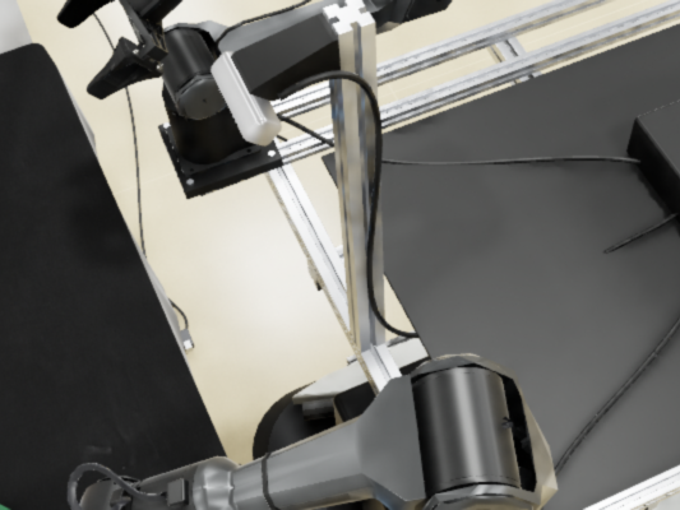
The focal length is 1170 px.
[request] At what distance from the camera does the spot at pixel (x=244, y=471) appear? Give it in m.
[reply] 0.74
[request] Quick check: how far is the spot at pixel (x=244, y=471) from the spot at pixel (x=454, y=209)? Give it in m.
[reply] 0.67
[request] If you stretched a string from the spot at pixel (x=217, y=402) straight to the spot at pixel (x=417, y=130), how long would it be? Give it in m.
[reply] 0.80
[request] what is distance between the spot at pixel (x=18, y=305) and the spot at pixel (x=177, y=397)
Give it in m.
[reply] 0.22
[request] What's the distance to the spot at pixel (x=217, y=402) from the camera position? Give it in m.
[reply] 2.03
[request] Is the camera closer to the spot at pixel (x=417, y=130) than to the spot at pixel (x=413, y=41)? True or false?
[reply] true
